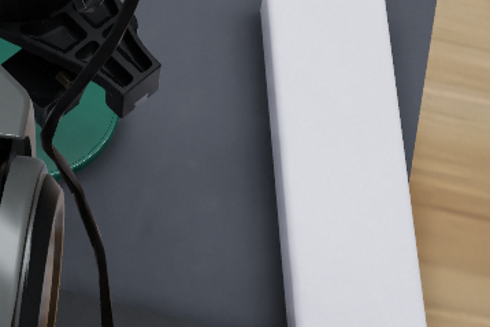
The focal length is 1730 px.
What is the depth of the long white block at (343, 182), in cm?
74.7
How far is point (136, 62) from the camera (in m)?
0.651
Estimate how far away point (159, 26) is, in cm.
83.5
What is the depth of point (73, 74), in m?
0.668
